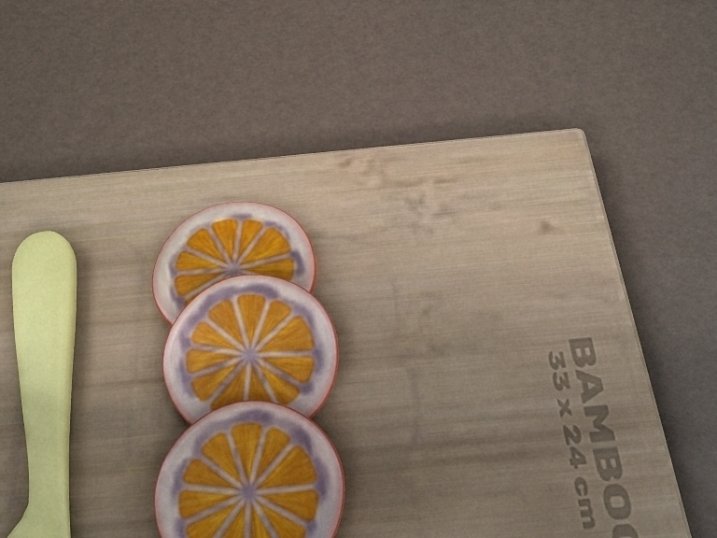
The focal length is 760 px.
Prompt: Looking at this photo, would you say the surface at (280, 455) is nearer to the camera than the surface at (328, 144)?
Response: yes

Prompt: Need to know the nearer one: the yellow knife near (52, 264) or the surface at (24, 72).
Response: the yellow knife near (52, 264)

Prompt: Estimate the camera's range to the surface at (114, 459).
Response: 23.7cm

